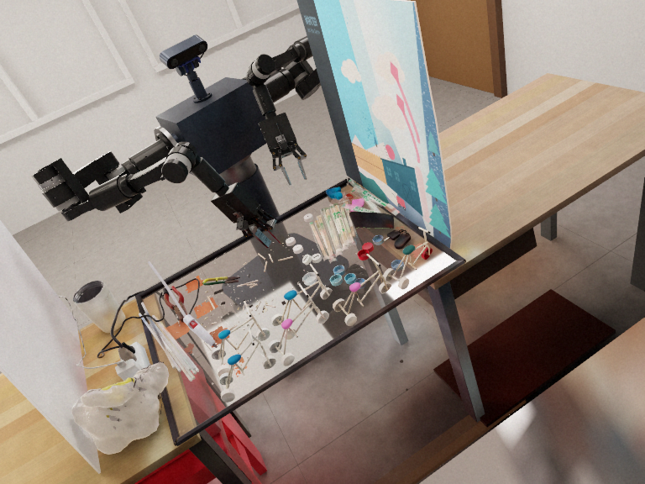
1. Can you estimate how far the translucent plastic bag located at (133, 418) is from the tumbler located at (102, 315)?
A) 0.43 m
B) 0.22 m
A)
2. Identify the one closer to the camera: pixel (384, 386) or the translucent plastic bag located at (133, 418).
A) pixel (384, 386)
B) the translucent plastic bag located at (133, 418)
B)
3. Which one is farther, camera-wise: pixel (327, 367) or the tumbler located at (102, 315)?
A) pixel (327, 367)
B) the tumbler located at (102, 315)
A)
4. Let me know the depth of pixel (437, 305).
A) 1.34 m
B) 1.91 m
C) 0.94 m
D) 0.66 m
A)
